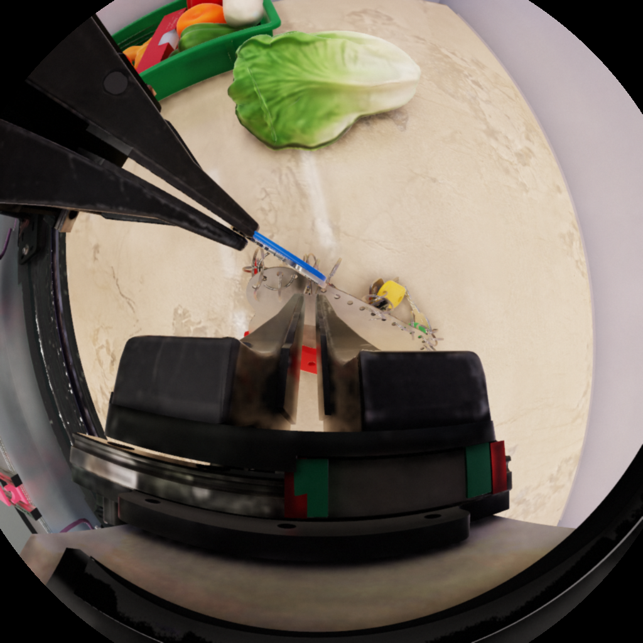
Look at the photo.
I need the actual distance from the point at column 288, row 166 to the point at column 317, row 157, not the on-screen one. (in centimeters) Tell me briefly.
About 3.0 cm apart.
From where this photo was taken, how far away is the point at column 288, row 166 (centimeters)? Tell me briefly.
Its depth is about 22.5 cm.
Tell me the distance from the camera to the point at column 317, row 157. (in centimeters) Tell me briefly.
Around 22.5 cm.
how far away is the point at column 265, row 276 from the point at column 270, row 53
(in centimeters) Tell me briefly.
Roughly 19.2 cm in a straight line.
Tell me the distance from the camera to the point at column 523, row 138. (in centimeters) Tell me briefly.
21.7 cm, roughly.
